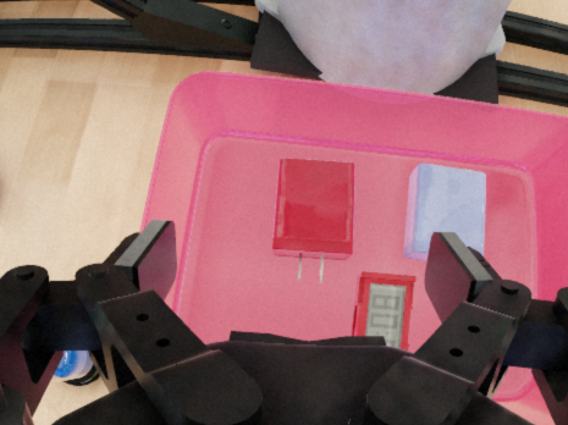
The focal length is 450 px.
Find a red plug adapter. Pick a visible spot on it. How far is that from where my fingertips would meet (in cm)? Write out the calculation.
Where the fingertips would meet: at (302, 247), depth ~ 15.0 cm
Red plug adapter: at (325, 205), depth ~ 25.7 cm
Forward = object depth - fingertip depth = 25.7 - 15.0 = 10.7 cm
Right of the fingertips ~ 1.9 cm
Down from the fingertips ~ -0.2 cm
Straight-line distance = sqrt(forward**2 + right**2 + down**2) = sqrt(10.7**2 + 1.9**2 + (-0.2)**2) = 10.9 cm
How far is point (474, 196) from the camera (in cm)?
25.7
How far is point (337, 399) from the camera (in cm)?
6.5
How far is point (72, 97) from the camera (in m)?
0.323
